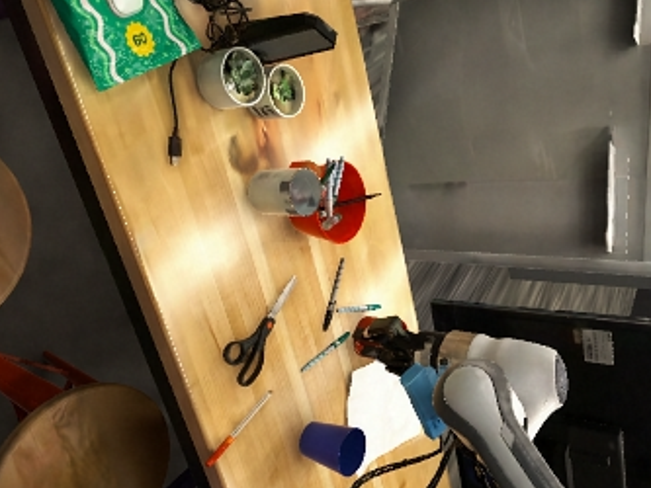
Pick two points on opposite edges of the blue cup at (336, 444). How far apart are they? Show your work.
Real size ≈ 11.4 cm
Edge pixels: (305, 429), (363, 458)
Apparent size = √((363 - 305)² + (458 - 429)²) = 65 px
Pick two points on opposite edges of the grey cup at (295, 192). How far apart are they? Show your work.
Real size ≈ 11.2 cm
Edge pixels: (248, 192), (322, 192)
Apparent size = 322 - 248 = 74 px
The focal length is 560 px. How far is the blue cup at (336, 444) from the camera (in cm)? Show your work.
Distance from the camera = focal length · real size / apparent size = 560 · 11.4 / 65 = 98.2 cm
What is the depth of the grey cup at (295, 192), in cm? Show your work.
Distance from the camera = focal length · real size / apparent size = 560 · 11.2 / 74 = 84.8 cm
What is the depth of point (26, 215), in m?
0.904
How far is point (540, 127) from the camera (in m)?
2.076
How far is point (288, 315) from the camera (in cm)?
95.5
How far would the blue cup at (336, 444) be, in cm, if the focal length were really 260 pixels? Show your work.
Distance from the camera = focal length · real size / apparent size = 260 · 11.4 / 65 = 45.6 cm
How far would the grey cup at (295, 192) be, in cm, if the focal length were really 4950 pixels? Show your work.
Distance from the camera = focal length · real size / apparent size = 4950 · 11.2 / 74 = 749.2 cm
